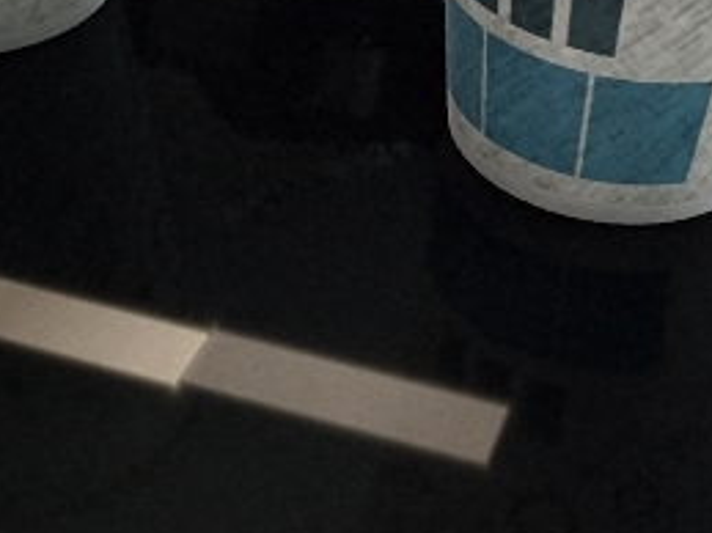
Please tell me the depth of the spot at pixel (108,149) as seen from the camera. I need it in inches. Number only.

10.5

distance from camera to the spot at pixel (152,284) (inches)? Number only.

9.5

What's the z-distance of the spot at pixel (509,4) from the camera (inches)? Number only.

9.2

Tell me the distance from the viewpoint to the spot at pixel (81,402). I need it in inches. Number only.

8.7

Distance of the spot at pixel (556,111) from the lens (inches)? Number only.

9.5

Work out how far the spot at pixel (342,438) is from the camera's viewpoint. I need it in inches. Number only.

8.6

Tell me how far into the scene the spot at pixel (504,328) sits, measured from the camera. I need it in inches. Number only.

9.2

The spot at pixel (556,111) from the spot at pixel (108,149), distance (inches)? Number only.

3.1

